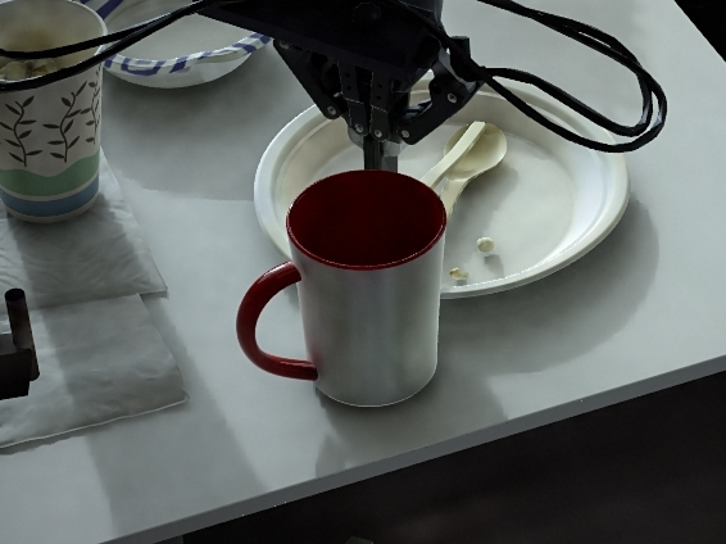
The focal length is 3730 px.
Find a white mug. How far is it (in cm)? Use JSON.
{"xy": [385, 281], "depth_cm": 203.2}
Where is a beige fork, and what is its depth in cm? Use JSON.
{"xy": [464, 146], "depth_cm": 225.8}
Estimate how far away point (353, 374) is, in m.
2.081
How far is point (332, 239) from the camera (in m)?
2.106
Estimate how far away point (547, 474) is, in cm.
315.1
